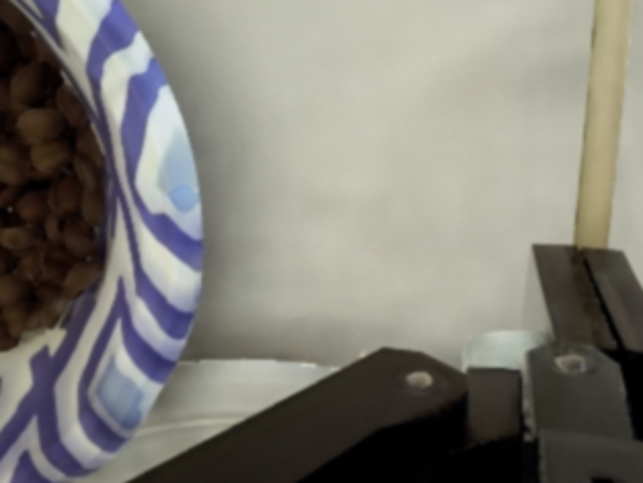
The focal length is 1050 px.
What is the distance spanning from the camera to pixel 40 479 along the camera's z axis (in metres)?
0.226

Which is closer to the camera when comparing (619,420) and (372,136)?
(619,420)

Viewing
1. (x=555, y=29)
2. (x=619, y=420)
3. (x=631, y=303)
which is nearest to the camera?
(x=619, y=420)

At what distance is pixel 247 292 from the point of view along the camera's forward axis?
252 millimetres

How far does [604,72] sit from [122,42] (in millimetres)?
86

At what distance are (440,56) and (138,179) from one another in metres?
0.072

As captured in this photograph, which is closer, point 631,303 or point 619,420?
point 619,420

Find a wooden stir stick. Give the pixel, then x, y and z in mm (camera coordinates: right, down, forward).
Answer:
(611,89), at (42, -22, 152)

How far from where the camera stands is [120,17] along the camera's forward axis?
189 millimetres

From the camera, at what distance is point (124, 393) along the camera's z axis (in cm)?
21.6

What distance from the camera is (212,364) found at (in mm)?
238

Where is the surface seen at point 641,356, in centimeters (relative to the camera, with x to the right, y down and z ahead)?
(4.0, 1.4, 13.0)

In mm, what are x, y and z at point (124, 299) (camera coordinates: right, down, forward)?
(-40, 12, 216)

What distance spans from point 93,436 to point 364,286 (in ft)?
0.231

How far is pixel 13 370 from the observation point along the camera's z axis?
9.58 inches

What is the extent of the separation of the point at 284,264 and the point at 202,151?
33mm

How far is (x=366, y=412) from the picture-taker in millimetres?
111

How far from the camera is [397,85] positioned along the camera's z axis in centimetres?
23.0
